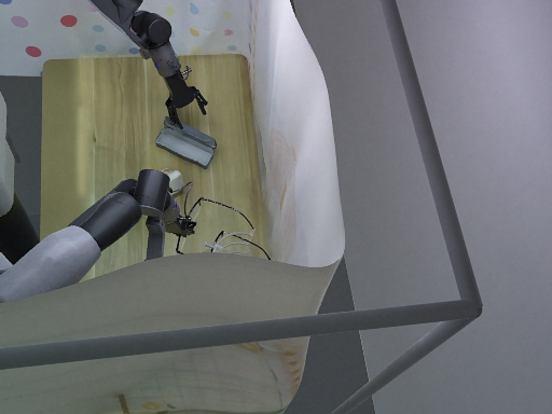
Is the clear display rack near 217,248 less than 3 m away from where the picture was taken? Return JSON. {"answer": true}
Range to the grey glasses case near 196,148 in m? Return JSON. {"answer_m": 1.83}
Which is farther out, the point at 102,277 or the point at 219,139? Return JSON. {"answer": "point at 219,139"}
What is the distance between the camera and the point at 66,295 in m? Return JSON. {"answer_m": 0.86}
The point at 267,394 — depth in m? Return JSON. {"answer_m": 1.41}
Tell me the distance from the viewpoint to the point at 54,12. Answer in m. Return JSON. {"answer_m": 1.78}
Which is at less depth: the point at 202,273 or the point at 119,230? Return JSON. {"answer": "point at 202,273"}
